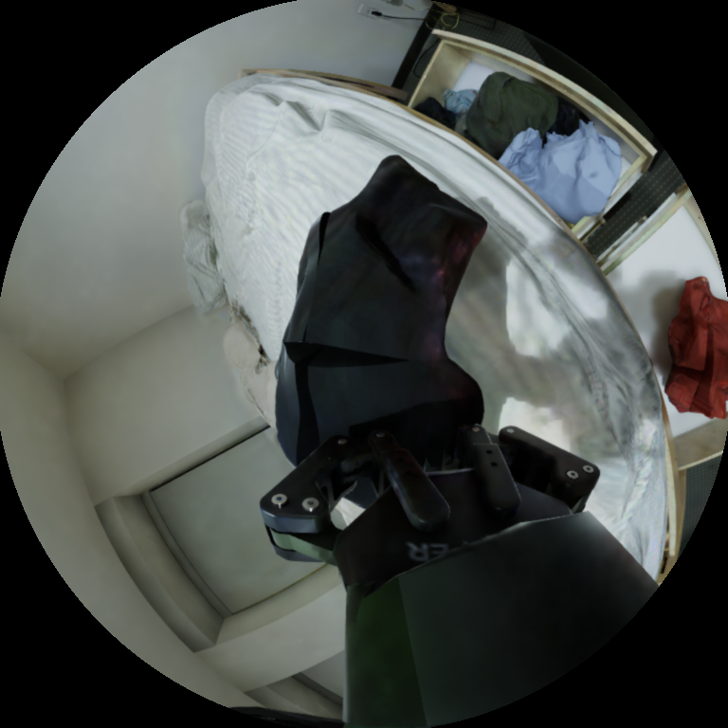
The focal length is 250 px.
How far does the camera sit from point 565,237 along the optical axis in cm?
16.8

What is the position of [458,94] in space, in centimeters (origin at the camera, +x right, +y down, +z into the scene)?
(27.3, -78.0, 39.9)

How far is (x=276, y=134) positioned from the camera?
291mm

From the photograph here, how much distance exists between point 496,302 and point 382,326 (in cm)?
12.8

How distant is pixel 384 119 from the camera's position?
0.225 meters

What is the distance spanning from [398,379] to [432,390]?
0.020 metres

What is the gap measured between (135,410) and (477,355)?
6.629 feet

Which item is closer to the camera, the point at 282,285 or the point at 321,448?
the point at 321,448

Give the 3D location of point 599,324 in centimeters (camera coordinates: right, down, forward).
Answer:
(22.6, -3.8, 16.8)

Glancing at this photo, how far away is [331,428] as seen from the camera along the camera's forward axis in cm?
13.1

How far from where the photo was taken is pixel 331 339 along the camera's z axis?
11.6cm

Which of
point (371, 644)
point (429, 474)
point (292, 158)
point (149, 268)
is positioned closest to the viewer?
point (371, 644)

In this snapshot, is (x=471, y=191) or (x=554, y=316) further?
(x=471, y=191)

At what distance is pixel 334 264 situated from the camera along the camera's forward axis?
11.7cm

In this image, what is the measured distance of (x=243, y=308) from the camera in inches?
39.58

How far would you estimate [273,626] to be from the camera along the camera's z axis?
96.4 cm

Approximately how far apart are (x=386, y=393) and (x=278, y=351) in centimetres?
70.9
